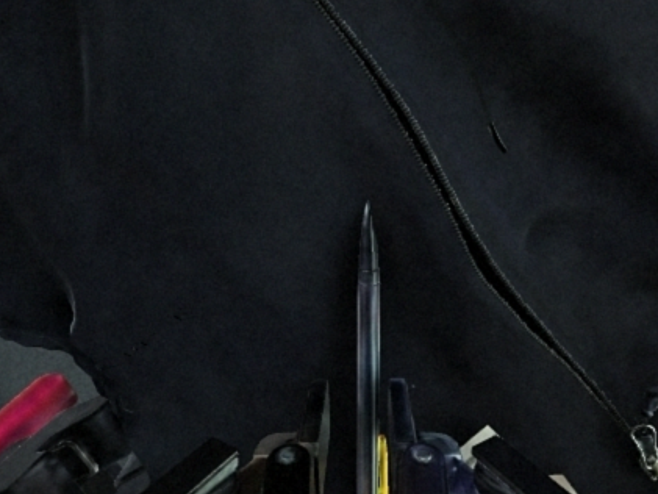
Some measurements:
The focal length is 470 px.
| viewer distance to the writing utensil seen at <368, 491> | 183 mm |
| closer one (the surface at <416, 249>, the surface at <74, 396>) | The surface at <416, 249> |
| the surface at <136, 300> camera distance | 185 mm |
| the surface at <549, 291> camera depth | 166 mm |
